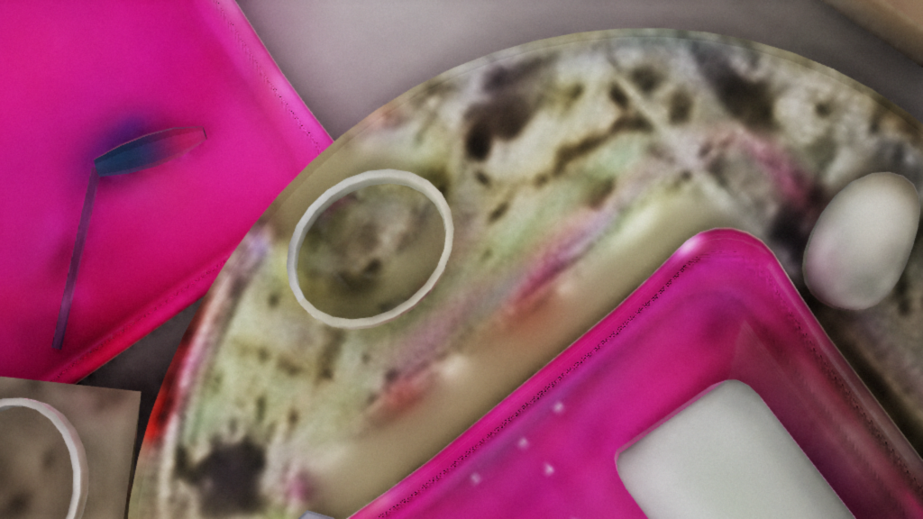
Query: I'd like to know the width of the ring at [316, 208]. [centimeters] Round it. Answer in a sentence.
Result: I'd put it at 3 centimeters.
